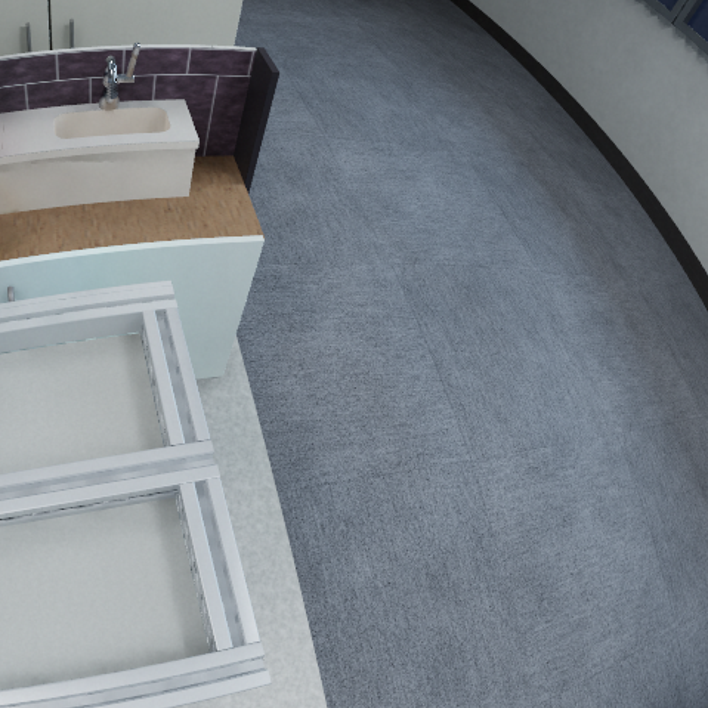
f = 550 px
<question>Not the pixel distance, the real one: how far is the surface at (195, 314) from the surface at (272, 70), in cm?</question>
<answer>44cm.</answer>
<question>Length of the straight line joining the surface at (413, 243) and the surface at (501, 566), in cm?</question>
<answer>96cm.</answer>
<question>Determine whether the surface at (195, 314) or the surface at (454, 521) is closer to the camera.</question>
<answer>The surface at (195, 314).</answer>
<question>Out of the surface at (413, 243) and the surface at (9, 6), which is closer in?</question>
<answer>The surface at (9, 6).</answer>
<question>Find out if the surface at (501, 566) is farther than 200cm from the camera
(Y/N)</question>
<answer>N.</answer>
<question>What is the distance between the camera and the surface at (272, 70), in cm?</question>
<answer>74cm.</answer>
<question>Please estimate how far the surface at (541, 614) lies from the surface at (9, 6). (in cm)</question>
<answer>184cm.</answer>
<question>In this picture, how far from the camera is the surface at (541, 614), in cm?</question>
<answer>117cm.</answer>
